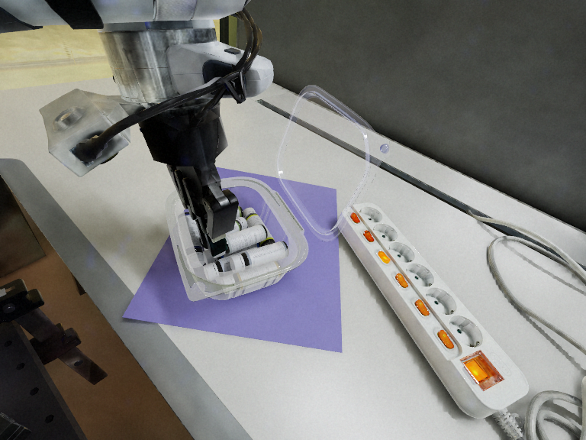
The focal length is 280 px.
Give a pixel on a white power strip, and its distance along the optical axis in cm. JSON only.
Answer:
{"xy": [460, 338], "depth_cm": 34.6}

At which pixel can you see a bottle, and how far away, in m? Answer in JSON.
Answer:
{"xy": [258, 236], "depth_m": 0.382}

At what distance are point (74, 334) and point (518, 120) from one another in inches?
34.53

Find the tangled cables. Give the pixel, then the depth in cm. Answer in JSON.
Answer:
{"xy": [581, 347], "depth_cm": 36.6}

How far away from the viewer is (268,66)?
0.23 meters

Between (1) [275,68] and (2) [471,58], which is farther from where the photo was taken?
(1) [275,68]

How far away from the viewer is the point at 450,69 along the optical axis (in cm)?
64.3

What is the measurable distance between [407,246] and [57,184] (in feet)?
1.87

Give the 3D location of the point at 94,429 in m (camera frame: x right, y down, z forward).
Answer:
(-0.561, 0.592, 0.787)

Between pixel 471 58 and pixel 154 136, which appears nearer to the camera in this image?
pixel 154 136

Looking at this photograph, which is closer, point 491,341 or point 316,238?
point 491,341

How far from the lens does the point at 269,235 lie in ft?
1.36

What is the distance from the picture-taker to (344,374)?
31.5 centimetres

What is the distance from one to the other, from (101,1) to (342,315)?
0.36m

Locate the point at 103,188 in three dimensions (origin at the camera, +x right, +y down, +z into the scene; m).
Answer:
(-0.317, -0.053, 0.466)

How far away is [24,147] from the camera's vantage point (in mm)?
508

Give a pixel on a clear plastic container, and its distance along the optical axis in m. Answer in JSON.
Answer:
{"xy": [330, 156], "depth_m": 0.341}

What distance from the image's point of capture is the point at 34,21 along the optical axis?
0.12m

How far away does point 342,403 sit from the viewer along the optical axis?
29.3 cm

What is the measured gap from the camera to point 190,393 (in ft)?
0.93

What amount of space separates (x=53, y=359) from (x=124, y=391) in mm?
686
